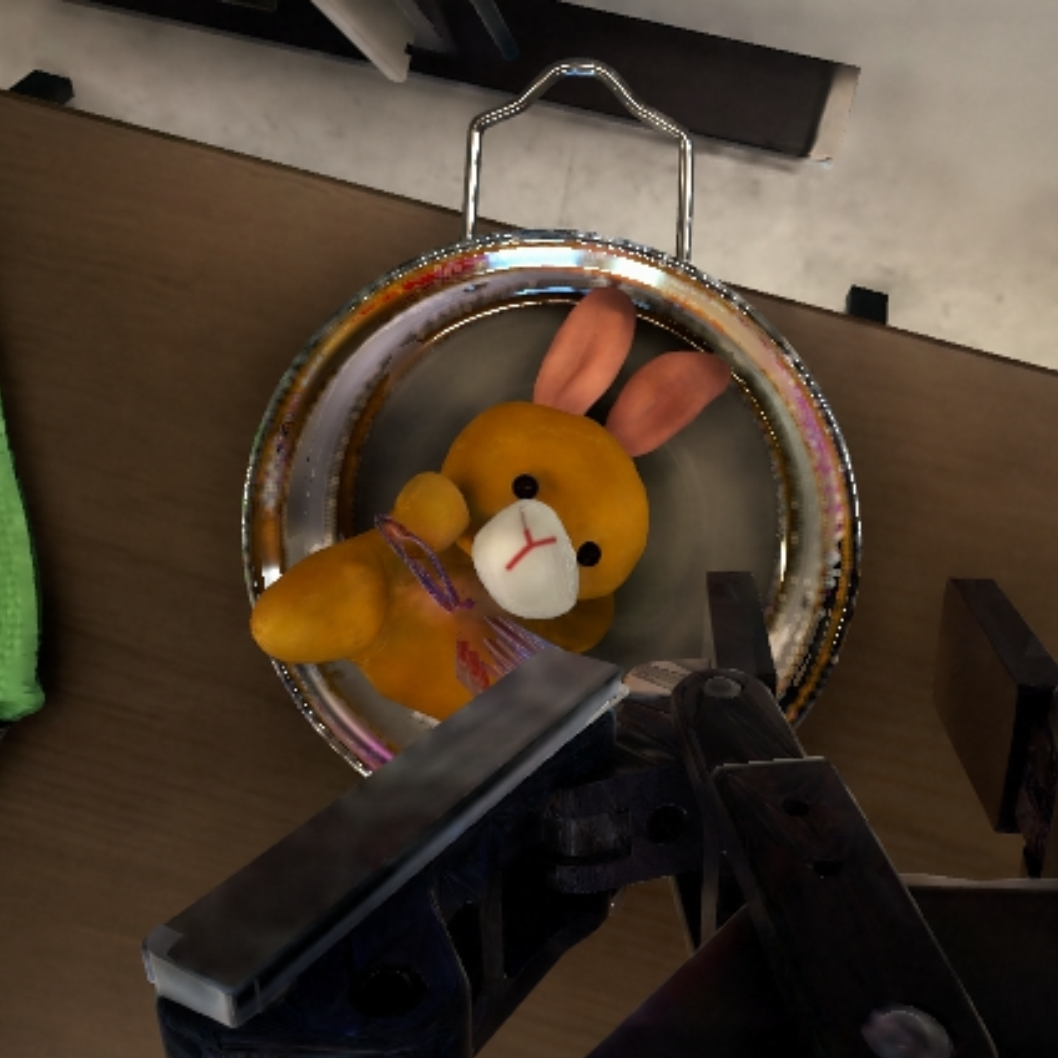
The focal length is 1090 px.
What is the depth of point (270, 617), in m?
0.161
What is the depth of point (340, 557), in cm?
16.9
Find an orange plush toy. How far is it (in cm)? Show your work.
Location: (430, 645)
Edge pixels: (365, 676), (715, 356)
Size in the image = √((715 − 365)² + (676 − 356)²) = 474 px
Actual size ≈ 8.0 cm
Distance = focal length × actual size / size in the image = 1090 × 8.0 / 474 = 18.4 cm
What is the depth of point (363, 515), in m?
0.205
